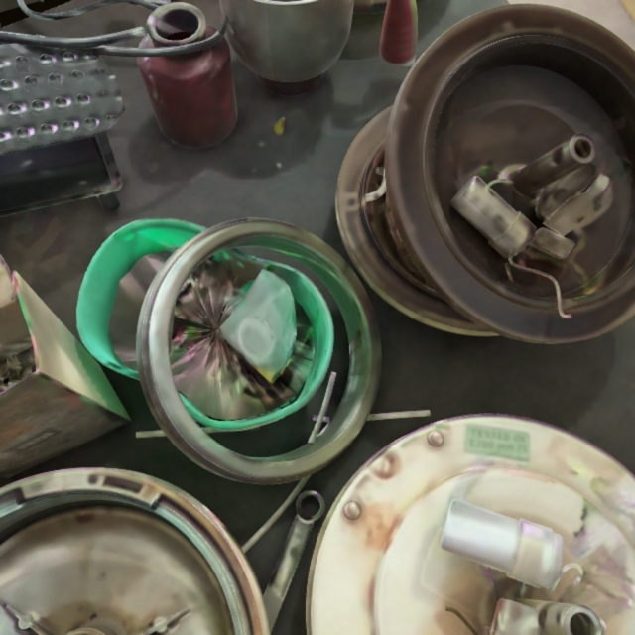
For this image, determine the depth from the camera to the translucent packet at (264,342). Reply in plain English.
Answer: The z-distance from the camera to the translucent packet at (264,342) is 33 cm.
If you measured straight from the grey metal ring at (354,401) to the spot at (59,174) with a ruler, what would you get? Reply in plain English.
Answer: The spot at (59,174) lies at a distance from the grey metal ring at (354,401) of about 24 cm.
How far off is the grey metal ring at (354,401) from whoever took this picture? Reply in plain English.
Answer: The range from the camera to the grey metal ring at (354,401) is 36 cm.
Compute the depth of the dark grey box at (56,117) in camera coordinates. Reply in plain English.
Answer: The dark grey box at (56,117) appears at a camera distance of 34 cm.
